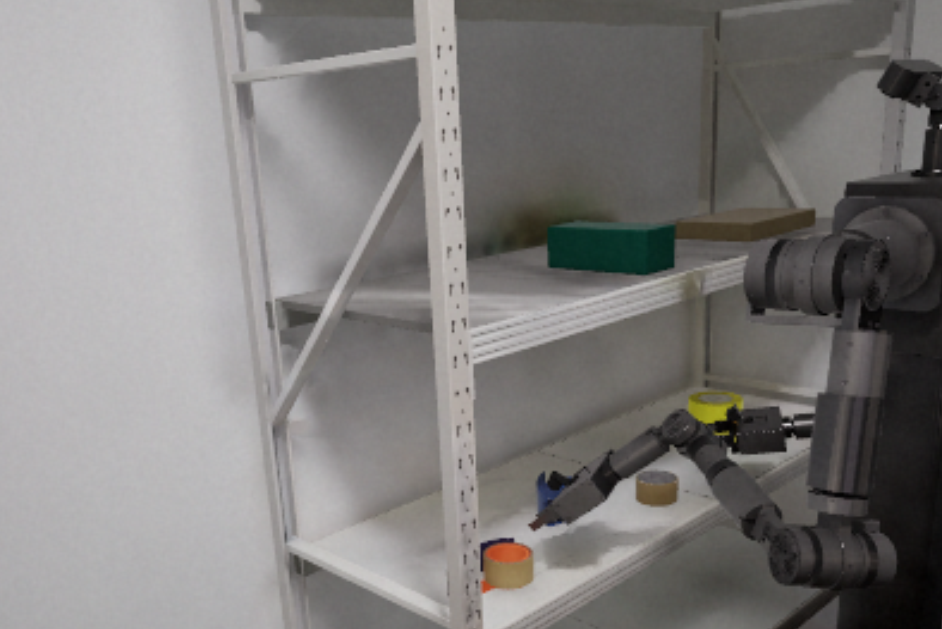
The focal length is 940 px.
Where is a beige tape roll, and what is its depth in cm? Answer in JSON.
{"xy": [505, 572], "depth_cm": 157.9}
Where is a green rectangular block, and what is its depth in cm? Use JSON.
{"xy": [629, 245], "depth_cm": 165.6}
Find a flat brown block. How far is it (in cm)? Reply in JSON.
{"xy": [787, 221], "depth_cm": 206.1}
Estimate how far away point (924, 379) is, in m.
1.50
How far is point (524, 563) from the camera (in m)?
1.58
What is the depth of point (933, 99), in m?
1.42
